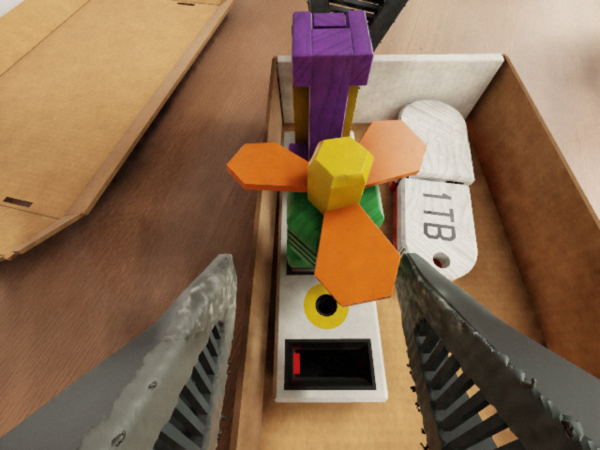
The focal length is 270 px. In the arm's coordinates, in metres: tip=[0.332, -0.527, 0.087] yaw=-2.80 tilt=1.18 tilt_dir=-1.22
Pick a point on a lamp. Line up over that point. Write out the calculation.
Lamp: at (322, 115)
Spot straight below the gripper: (313, 298)
Offset right in the picture ≈ 0.004 m
Offset up in the picture ≈ 0.068 m
Picture right, in the arm's axes = (cos(yaw), sin(yaw)) = (cos(-2.80), sin(-2.80)) = (-0.942, -0.335)
Picture up, in the arm's axes = (-sin(yaw), cos(yaw)) = (0.335, -0.942)
Move = offset right * picture right + offset up * picture up = 0.004 * (-0.942, -0.335) + 0.068 * (0.335, -0.942) = (0.019, -0.065) m
New position = tip + move = (0.332, -0.527) + (0.019, -0.065) = (0.351, -0.592) m
Distance to move = sqrt(0.019^2 + (-0.065)^2) = 0.068 m
Lined up before moving (within 0.02 m)? 0.068 >= 0.02, so no
